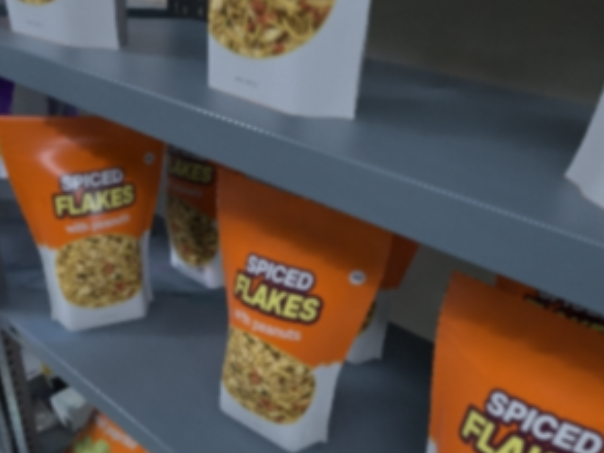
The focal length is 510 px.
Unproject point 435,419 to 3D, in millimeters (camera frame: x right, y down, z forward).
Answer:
(114, 166, 419)

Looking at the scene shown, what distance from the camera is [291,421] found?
0.515 m

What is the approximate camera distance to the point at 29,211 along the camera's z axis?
0.625 m

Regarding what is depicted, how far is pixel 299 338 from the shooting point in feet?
1.565

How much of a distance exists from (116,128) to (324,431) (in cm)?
44.1

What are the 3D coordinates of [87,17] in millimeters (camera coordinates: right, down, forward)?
(-201, -192, 494)

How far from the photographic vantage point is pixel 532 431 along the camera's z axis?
340 mm

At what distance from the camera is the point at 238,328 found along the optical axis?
19.93 inches

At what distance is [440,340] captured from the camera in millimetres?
398

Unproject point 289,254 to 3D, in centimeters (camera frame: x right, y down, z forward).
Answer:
(-1.1, 3.0, 47.5)

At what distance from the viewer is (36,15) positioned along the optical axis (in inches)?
19.84

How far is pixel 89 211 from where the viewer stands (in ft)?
2.058

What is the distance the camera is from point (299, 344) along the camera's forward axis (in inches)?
18.85
